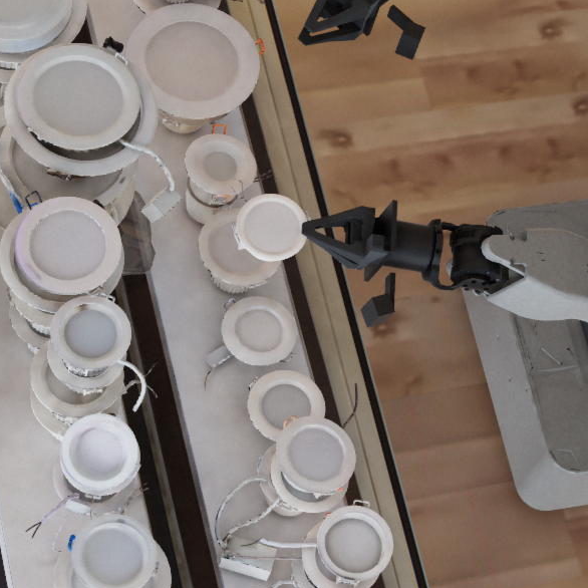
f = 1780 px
[INFO] the white small ring downlight seen at [210, 189] depth: 7.3 ft
[INFO] the big flat white downlight seen at [218, 64] depth: 7.5 ft
[INFO] pixel [224, 25] depth: 7.6 ft
